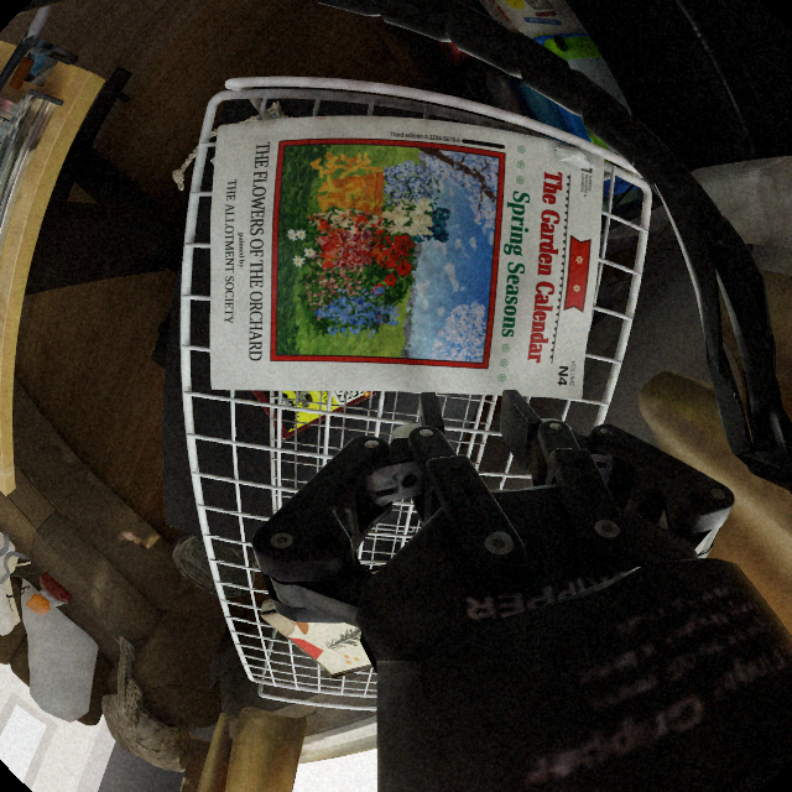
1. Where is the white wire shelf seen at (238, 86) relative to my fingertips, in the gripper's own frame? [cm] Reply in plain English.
The hand-frame displacement from the fingertips to the white wire shelf seen at (238, 86) is 10.6 cm to the left, 15.9 cm up and 0.9 cm forward.
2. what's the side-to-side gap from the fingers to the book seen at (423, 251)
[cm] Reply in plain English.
In the left-right direction, the book seen at (423, 251) is displaced from the claw by 2.0 cm to the left.
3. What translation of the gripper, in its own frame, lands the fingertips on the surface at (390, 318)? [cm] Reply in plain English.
The hand-frame displacement from the fingertips to the surface at (390, 318) is 3.5 cm to the left, 4.0 cm up and 1.5 cm forward.
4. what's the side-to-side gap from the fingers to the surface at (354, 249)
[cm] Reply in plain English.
In the left-right direction, the surface at (354, 249) is displaced from the claw by 5.2 cm to the left.
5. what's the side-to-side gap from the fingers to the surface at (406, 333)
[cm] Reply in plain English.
In the left-right direction, the surface at (406, 333) is displaced from the claw by 2.8 cm to the left.
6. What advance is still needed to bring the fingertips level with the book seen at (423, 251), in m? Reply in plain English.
The gripper's remaining advance to be level with the book seen at (423, 251) is 0.017 m.
